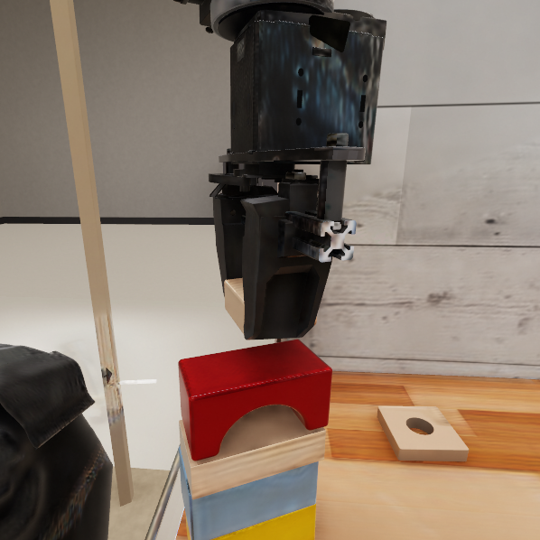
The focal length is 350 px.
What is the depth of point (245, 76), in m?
0.115
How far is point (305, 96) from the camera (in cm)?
11.3
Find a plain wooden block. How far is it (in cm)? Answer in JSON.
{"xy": [236, 289], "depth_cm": 14.1}
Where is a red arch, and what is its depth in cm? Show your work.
Location: (264, 370)
Endpoints: (180, 411), (331, 384)
Apparent span = √((331 - 180)² + (411 - 384)²) = 153 px
True span ≈ 6.4 cm
Depth = focal length · true span / apparent span = 350 · 6.4 / 153 = 14.6 cm
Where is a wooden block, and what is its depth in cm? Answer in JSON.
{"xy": [401, 422], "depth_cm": 25.2}
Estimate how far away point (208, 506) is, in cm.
14.8
